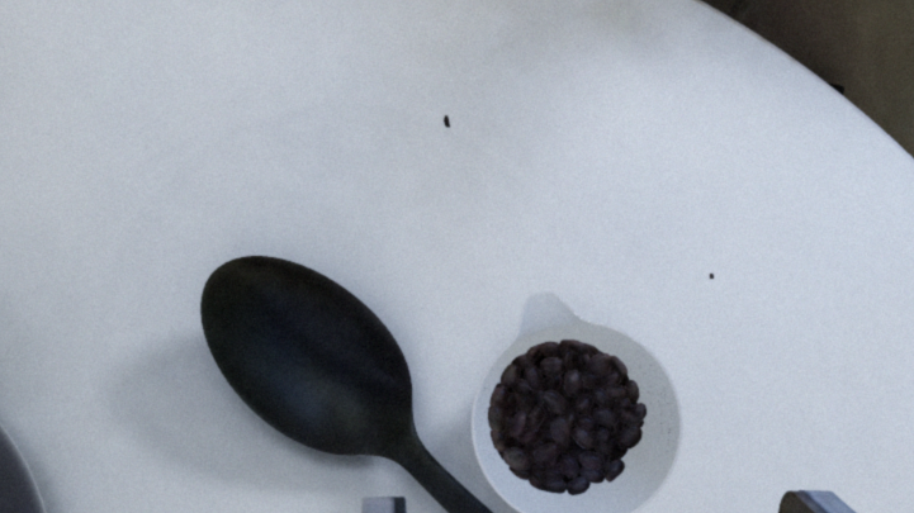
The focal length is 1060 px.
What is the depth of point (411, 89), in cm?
51.0
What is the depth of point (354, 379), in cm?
50.4
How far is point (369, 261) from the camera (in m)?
0.509
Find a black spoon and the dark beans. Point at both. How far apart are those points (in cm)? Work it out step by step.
Black spoon: pixel (323, 345), depth ≈ 50.3 cm
Dark beans: pixel (592, 378), depth ≈ 46.9 cm
Difference across the image ≈ 12.3 cm
Depth difference = 50.3 - 46.9 = 3.4 cm
Distance = √(difference across the image² + depth difference²) = √(12.3² + 3.4²) = 12.8 cm
